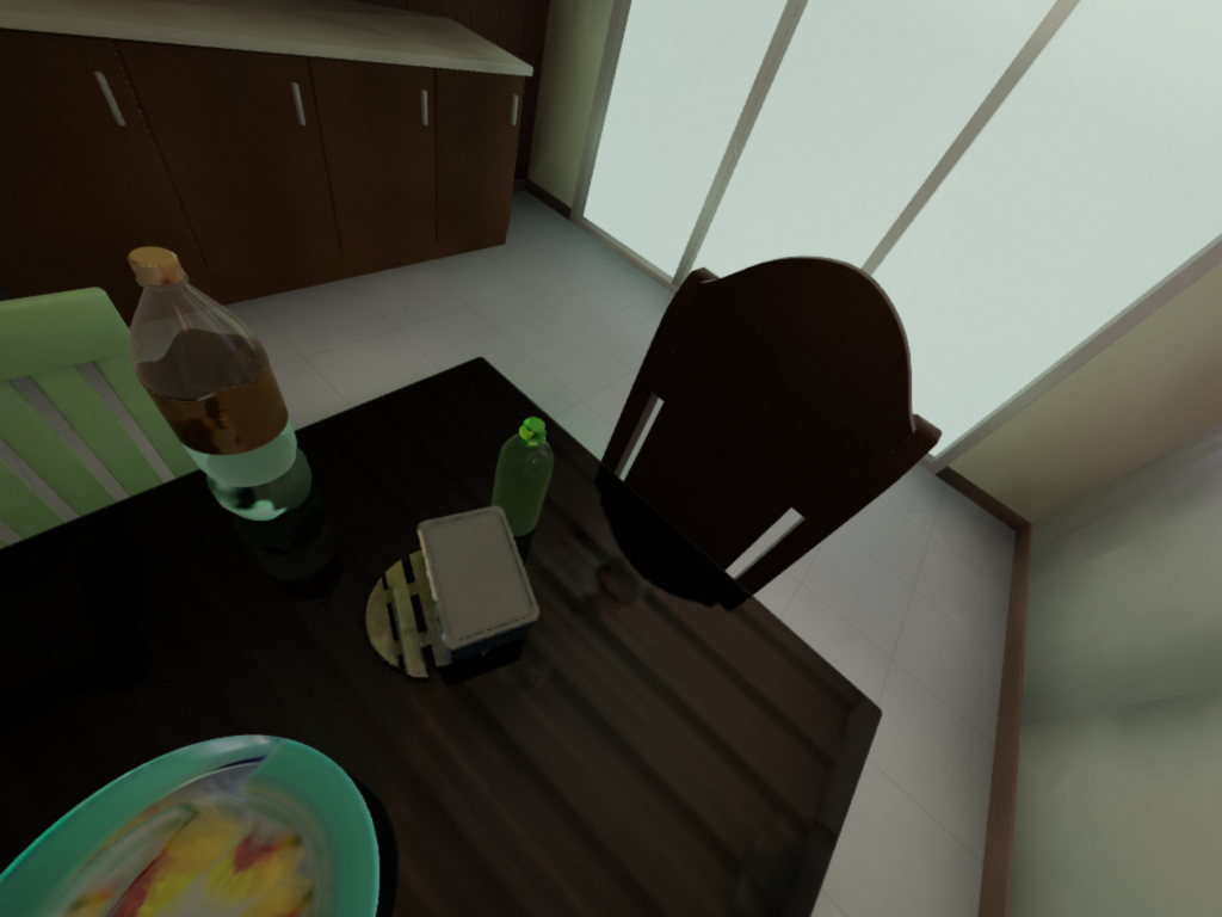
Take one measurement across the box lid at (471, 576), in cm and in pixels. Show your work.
Real size ≈ 11.3 cm
Edges: (429, 587), (523, 565)
Size in pixels = sqrt((523 - 429)^2 + (587 - 565)^2) = 97 px
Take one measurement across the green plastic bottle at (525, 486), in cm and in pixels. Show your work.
Real size ≈ 7.4 cm
Edges: (494, 479), (546, 491)
Size in pixels = sqrt((546 - 494)^2 + (491 - 479)^2) = 53 px
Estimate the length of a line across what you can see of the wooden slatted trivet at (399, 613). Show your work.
Real size ≈ 14.7 cm
Edges: (387, 569), (418, 678)
Size in pixels = sqrt((418 - 387)^2 + (678 - 569)^2) = 113 px
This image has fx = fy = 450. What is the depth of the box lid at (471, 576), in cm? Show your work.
Distance = focal length * real size / size in pixels = 450 * 11.3 / 97 = 52.4 cm
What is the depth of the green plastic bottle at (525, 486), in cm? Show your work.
Distance = focal length * real size / size in pixels = 450 * 7.4 / 53 = 62.8 cm
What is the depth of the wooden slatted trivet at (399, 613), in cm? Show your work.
Distance = focal length * real size / size in pixels = 450 * 14.7 / 113 = 58.5 cm
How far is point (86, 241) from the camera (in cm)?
141.4
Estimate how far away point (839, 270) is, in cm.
58.6
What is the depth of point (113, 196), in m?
1.395
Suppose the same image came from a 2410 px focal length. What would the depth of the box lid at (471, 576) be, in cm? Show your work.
Distance = focal length * real size / size in pixels = 2410 * 11.3 / 97 = 280.8 cm
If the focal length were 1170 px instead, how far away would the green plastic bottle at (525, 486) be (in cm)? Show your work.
Distance = focal length * real size / size in pixels = 1170 * 7.4 / 53 = 163.4 cm
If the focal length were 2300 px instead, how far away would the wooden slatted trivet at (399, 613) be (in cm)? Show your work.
Distance = focal length * real size / size in pixels = 2300 * 14.7 / 113 = 299.2 cm
